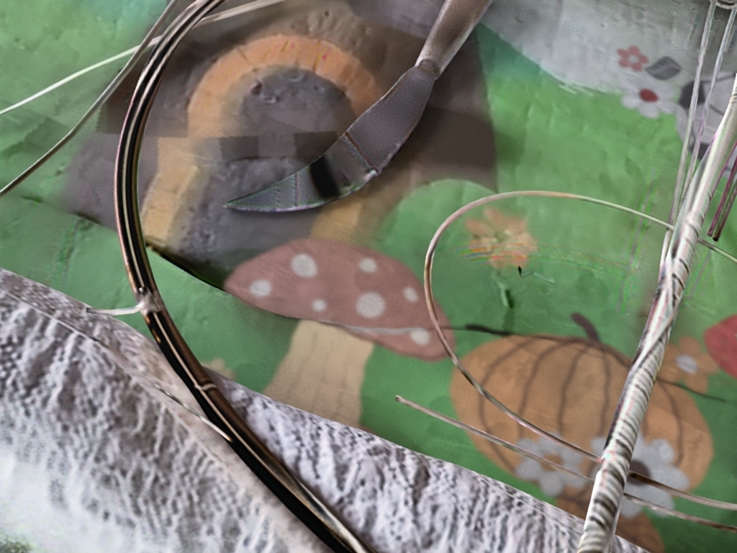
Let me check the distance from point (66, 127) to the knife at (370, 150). 15.6 cm
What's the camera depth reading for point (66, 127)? 74.5 cm
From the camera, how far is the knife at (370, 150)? 76.4 cm
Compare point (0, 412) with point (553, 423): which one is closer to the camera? Point (0, 412)
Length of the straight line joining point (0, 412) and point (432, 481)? 17.9 cm
